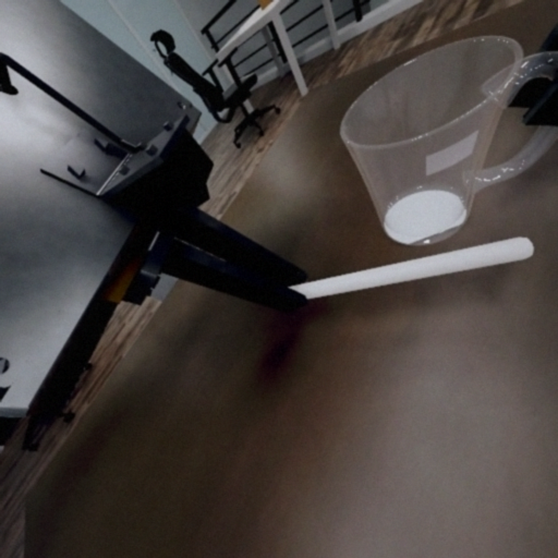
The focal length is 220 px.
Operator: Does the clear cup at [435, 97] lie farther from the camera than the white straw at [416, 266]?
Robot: yes
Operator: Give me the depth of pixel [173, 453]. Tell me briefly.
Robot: About 0.206m from the camera.
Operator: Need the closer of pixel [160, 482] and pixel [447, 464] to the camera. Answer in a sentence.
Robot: Pixel [447, 464] is nearer.
